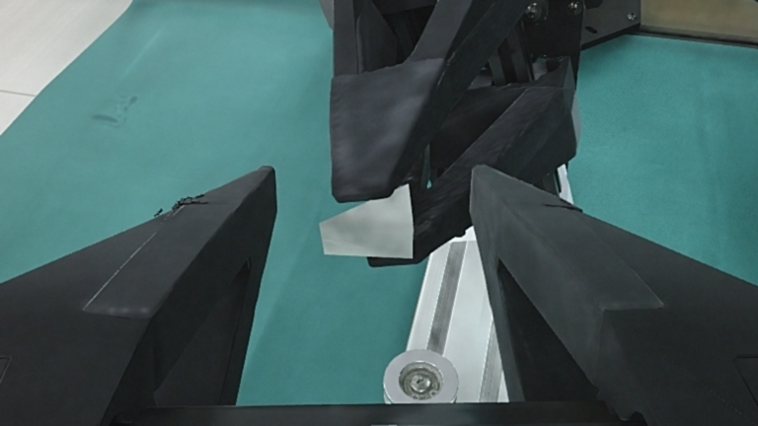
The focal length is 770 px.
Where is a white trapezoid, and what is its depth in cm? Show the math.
Position in the image: (357, 227)
Edges: (320, 231), (412, 221)
Apparent size = sqrt((412 - 320)^2 + (231 - 221)^2) = 93 px
Physical size: about 2.0 cm
Depth = focal length * physical size / apparent size = 770 * 2.0 / 93 = 16.6 cm
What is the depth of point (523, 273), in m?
0.118
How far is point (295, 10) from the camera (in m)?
0.656
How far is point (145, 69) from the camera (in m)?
0.613
